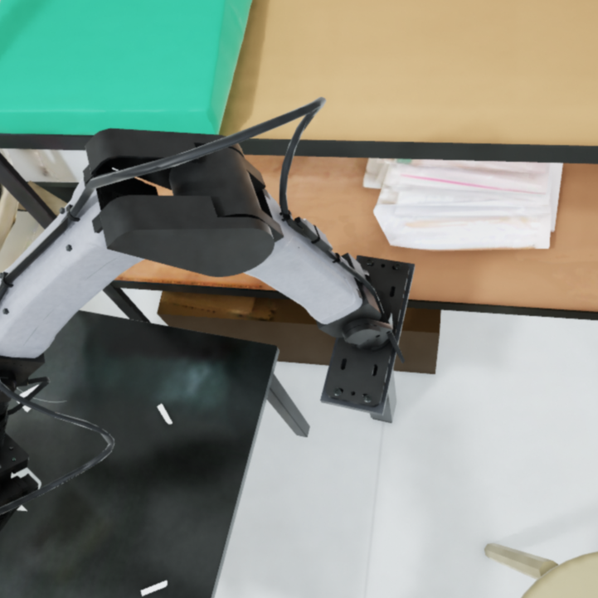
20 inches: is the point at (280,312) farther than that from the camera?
yes

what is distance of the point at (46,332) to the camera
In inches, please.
20.3

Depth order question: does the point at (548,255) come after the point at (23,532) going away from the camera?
yes

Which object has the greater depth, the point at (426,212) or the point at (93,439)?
point at (426,212)

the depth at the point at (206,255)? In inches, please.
17.8

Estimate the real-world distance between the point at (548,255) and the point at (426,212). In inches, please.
7.8

